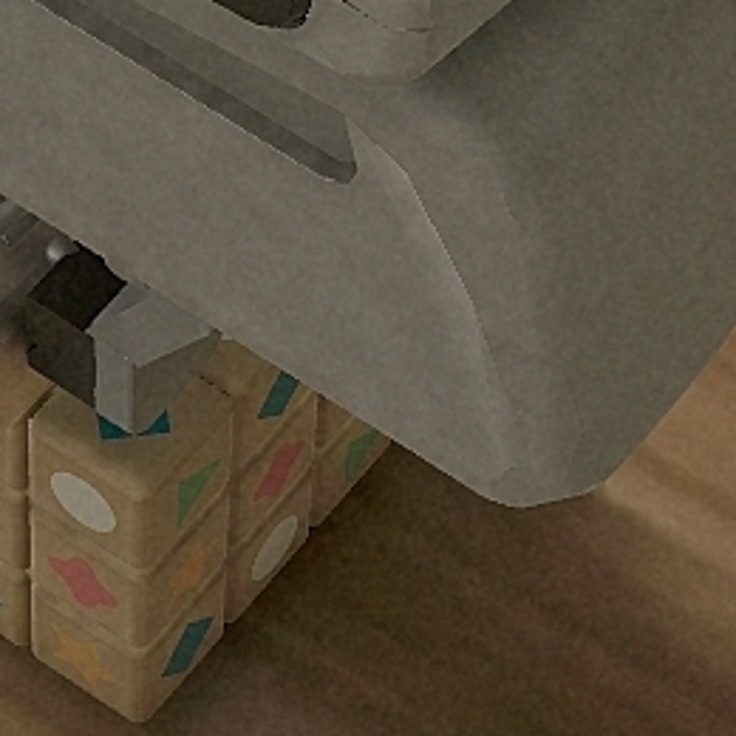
* **closer to camera (pixel (222,618) vs pixel (527,188)):** pixel (527,188)
* **pixel (564,556) depth estimate:** 682 mm
* **pixel (564,440) z distance from camera:** 492 mm
* **closer to viewer pixel (134,338) vs pixel (176,607):** pixel (134,338)
* **pixel (646,69) distance from lens:** 470 mm
* **est. distance pixel (176,607) to pixel (564,440):** 163 mm
